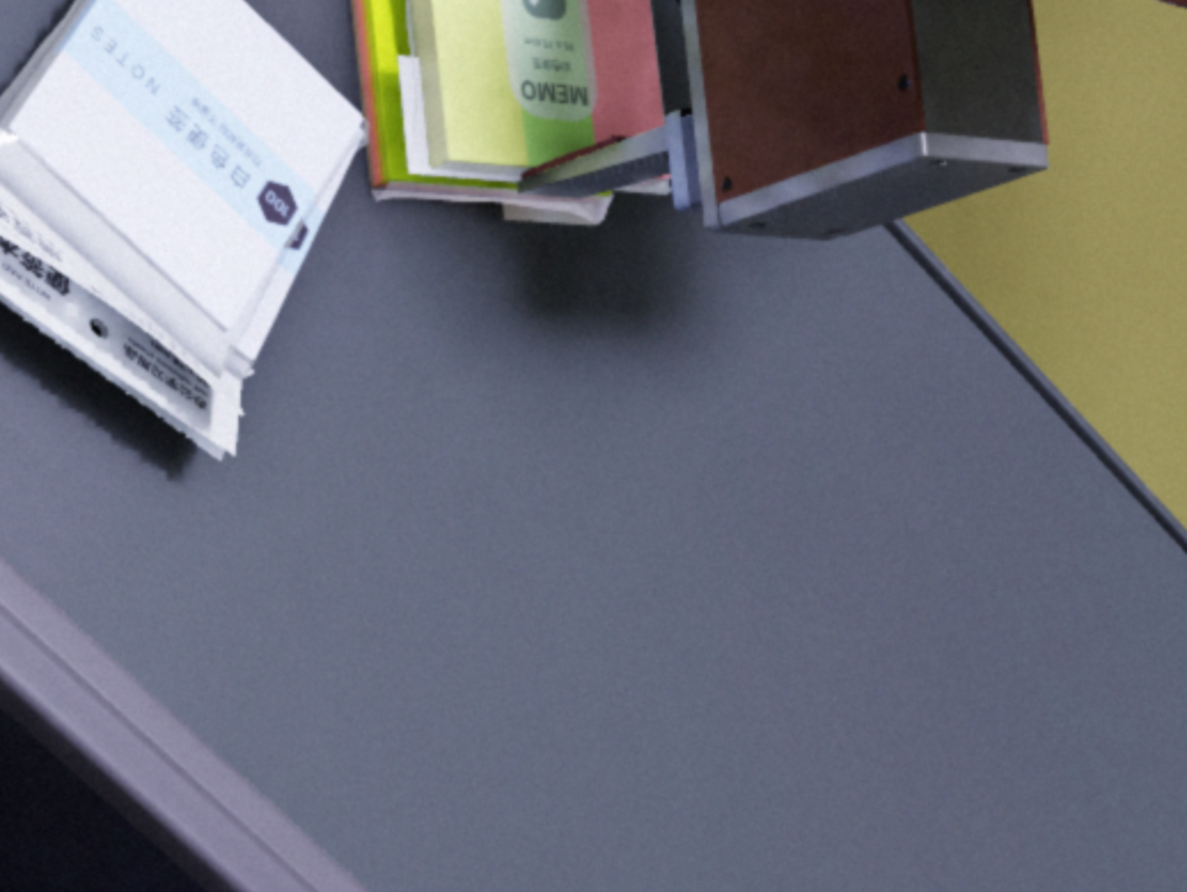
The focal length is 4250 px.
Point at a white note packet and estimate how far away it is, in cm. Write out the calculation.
Pixel: (184, 180)
Edges: (37, 50), (297, 234)
Apparent size = sqrt((297 - 37)^2 + (234 - 50)^2) = 319 px
Actual size ≈ 8.3 cm
Distance = focal length * actual size / apparent size = 4250 * 8.3 / 319 = 110.6 cm
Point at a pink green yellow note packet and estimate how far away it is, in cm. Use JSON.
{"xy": [498, 69], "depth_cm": 115.2}
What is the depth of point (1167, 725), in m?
1.326
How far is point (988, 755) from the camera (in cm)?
127.0
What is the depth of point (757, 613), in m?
1.220
